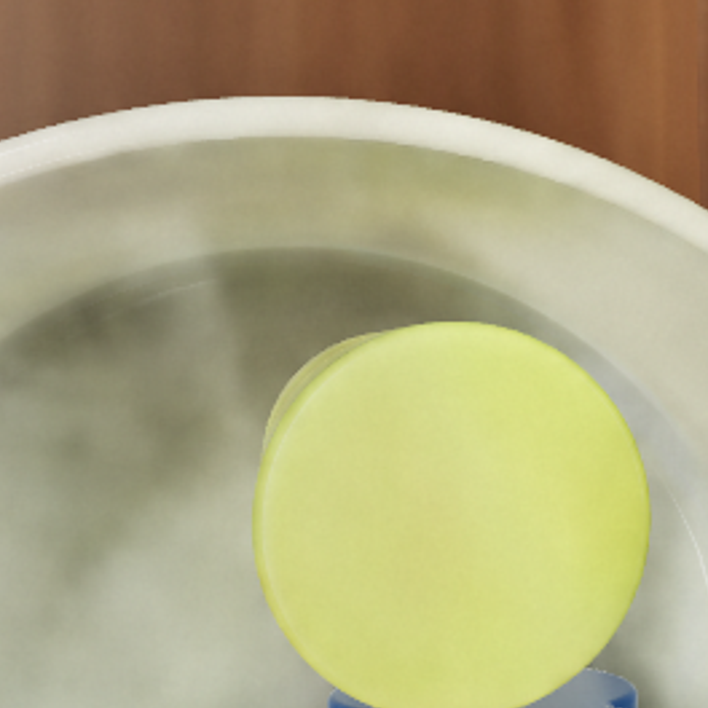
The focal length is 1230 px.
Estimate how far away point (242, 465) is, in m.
0.14
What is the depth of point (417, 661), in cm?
9.1
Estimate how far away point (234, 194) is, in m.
0.11
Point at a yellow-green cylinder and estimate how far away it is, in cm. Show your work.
Position in the image: (422, 451)
Opposite edges: (252, 521), (651, 521)
Apparent size = 651 − 252 = 399 px
Physical size ≈ 2.9 cm
Depth = focal length × physical size ÷ apparent size = 1230 × 2.9 ÷ 399 = 8.9 cm
